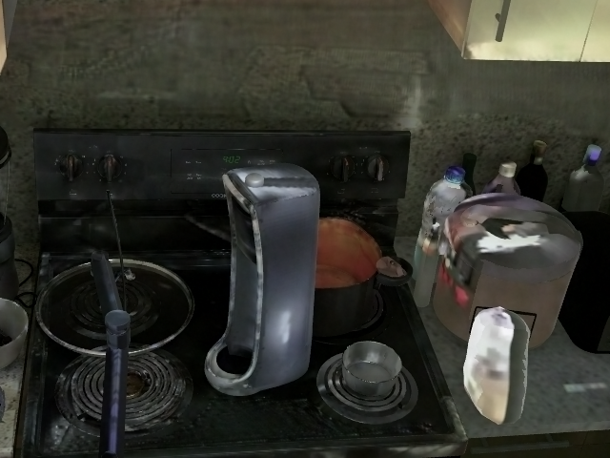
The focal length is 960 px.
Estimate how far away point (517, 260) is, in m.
1.830
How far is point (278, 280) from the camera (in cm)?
161.7
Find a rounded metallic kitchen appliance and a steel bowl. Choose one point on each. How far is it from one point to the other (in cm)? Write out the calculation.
Rounded metallic kitchen appliance: pixel (535, 262), depth ≈ 182.7 cm
Steel bowl: pixel (369, 364), depth ≈ 181.2 cm
Offset in the image plane ≈ 36.9 cm
Depth offset = 182.7 − 181.2 = 1.5 cm
Total distance = √(offset in the image plane² + depth offset²) = √(36.9² + 1.5²) = 36.9 cm
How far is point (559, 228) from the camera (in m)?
1.891
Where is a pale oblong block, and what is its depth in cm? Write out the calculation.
Position in the image: (497, 365)
Edges: (492, 420), (499, 307)
Apparent size = √((499 − 492)² + (420 − 307)²) = 113 px
True size ≈ 21.1 cm
Depth = focal length × true size / apparent size = 960 × 21.1 / 113 = 179.3 cm
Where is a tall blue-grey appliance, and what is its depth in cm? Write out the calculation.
Position in the image: (275, 271)
Edges: (230, 276), (315, 284)
Apparent size = √((315 − 230)² + (284 − 276)²) = 85 px
True size ≈ 15.1 cm
Depth = focal length × true size / apparent size = 960 × 15.1 / 85 = 170.5 cm
